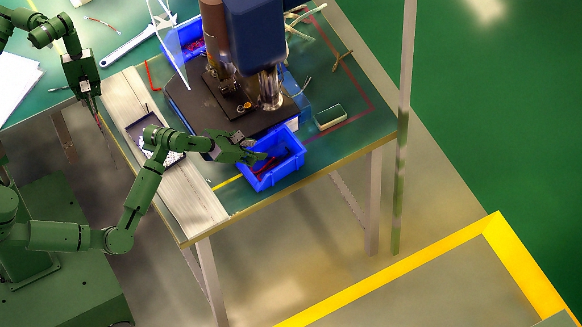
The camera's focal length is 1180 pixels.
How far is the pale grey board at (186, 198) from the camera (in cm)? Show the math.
True size ≈ 14.1 cm
Edge pixels: (168, 211), (208, 184)
Size in pixels = √((208 − 168)² + (211 − 184)²) = 48 px
Distance from the camera = focal length × true size / size in pixels = 1180 × 14.1 / 48 = 346.6 cm
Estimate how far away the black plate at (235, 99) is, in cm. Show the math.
True size ≈ 8.6 cm
Edge pixels: (216, 100), (239, 85)
Size in pixels = √((239 − 216)² + (100 − 85)²) = 27 px
Distance from the camera = focal length × true size / size in pixels = 1180 × 8.6 / 27 = 375.9 cm
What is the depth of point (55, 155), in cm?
451.1
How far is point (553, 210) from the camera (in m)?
4.291
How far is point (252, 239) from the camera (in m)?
4.288
